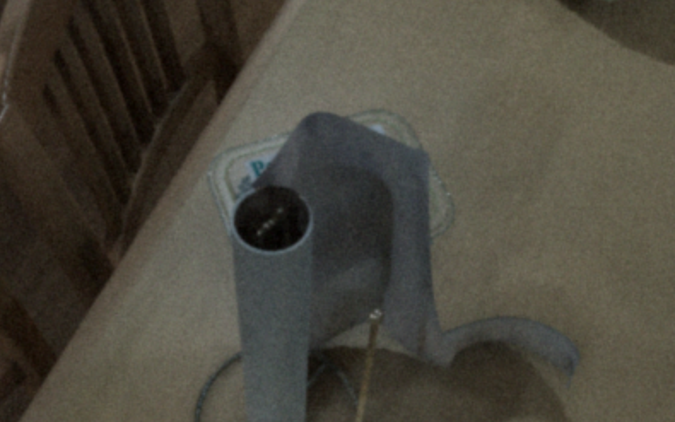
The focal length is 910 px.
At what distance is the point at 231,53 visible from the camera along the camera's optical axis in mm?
1213

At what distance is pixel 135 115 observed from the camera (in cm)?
105.9

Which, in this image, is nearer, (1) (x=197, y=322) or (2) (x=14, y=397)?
(1) (x=197, y=322)

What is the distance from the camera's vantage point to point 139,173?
107.6 cm

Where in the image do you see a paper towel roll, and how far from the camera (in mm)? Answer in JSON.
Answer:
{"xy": [358, 187], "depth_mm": 581}

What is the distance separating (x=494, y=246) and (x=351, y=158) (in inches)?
11.17

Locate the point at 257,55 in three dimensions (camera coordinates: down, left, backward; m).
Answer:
(-0.158, 0.082, -0.912)

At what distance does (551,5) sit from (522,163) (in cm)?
22.0

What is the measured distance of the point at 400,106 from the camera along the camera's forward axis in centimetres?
87.9

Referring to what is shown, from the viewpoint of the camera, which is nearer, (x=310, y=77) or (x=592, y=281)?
(x=592, y=281)

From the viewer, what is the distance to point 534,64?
0.919m

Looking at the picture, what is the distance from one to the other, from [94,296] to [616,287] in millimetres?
501

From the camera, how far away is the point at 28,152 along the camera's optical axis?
0.751 meters

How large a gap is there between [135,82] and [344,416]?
508 mm

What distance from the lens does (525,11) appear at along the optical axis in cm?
96.2

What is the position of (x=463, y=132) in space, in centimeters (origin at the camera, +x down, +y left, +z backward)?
(-7.5, -12.0, -86.5)

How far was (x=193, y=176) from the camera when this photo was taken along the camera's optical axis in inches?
32.32

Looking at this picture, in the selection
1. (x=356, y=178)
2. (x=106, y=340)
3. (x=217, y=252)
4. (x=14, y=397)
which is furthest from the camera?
(x=14, y=397)
